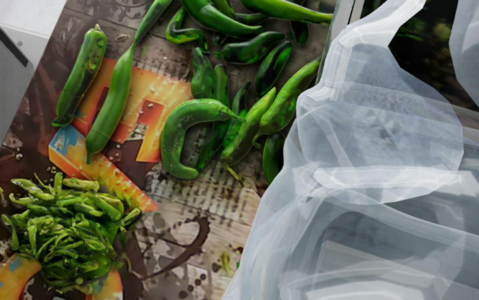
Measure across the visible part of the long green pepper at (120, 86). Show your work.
Physical size ≈ 2.3 cm
Opposite edges: (110, 83), (129, 90)
Size in the image = √((129 − 110)² + (90 − 83)²) = 20 px
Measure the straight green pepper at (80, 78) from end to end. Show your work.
Physical size ≈ 12.7 cm
Opposite edges: (61, 126), (101, 29)
Size in the image = √((101 − 61)² + (126 − 29)²) = 105 px
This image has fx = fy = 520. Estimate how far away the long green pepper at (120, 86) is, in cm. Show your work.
Distance from the camera = focal length × physical size / size in the image = 520 × 2.3 / 20 = 59.8 cm
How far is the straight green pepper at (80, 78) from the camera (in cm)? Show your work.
Distance from the camera = focal length × physical size / size in the image = 520 × 12.7 / 105 = 62.9 cm
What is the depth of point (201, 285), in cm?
59.2
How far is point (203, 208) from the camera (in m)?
0.613
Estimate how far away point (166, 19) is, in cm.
66.8
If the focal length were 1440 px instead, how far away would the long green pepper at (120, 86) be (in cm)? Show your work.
Distance from the camera = focal length × physical size / size in the image = 1440 × 2.3 / 20 = 165.6 cm
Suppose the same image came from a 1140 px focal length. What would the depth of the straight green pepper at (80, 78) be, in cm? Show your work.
Distance from the camera = focal length × physical size / size in the image = 1140 × 12.7 / 105 = 137.9 cm
